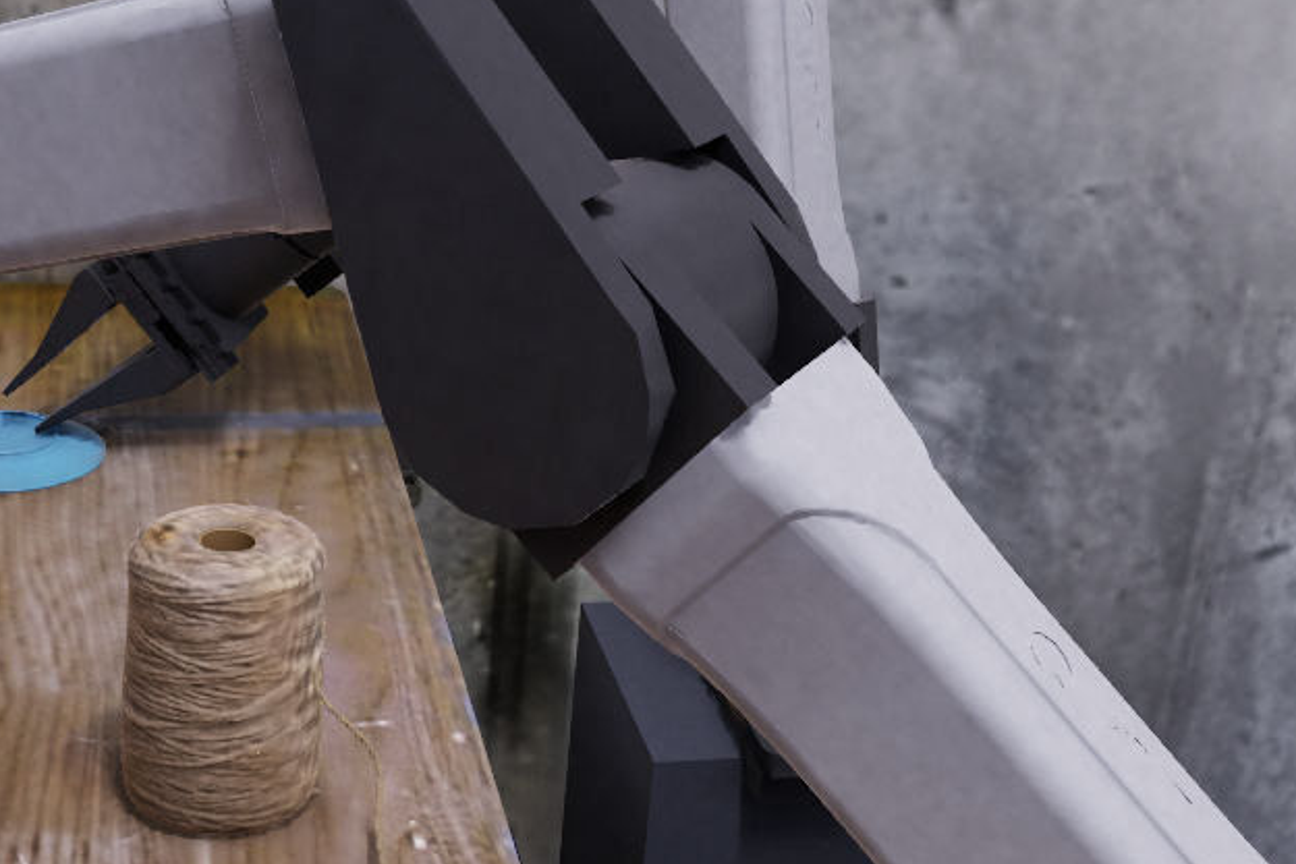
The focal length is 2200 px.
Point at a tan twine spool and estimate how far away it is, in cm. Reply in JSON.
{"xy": [235, 722], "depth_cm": 76.6}
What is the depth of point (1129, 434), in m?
1.521
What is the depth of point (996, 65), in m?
1.387
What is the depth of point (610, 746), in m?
0.940
